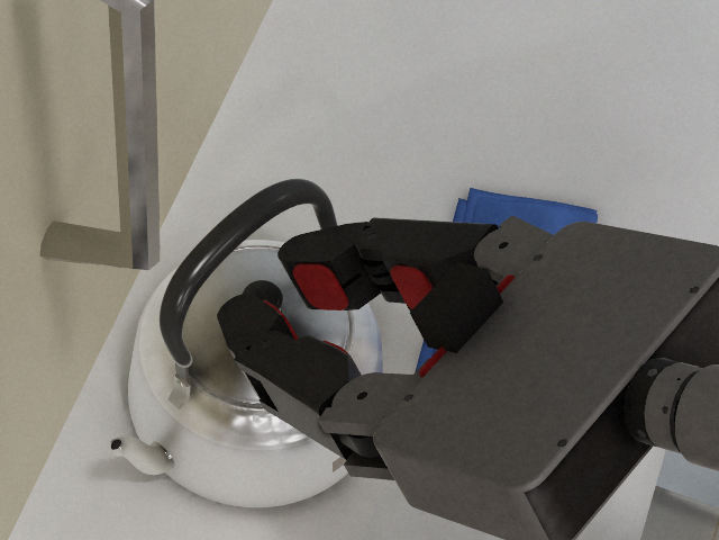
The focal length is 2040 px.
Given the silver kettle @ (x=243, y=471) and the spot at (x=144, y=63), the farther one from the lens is the silver kettle @ (x=243, y=471).
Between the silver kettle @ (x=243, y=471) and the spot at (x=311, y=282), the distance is 5 in.
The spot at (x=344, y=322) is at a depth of 49 in.
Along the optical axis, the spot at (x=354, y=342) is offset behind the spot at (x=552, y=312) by 8 in.
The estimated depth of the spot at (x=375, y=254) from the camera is 45 in.
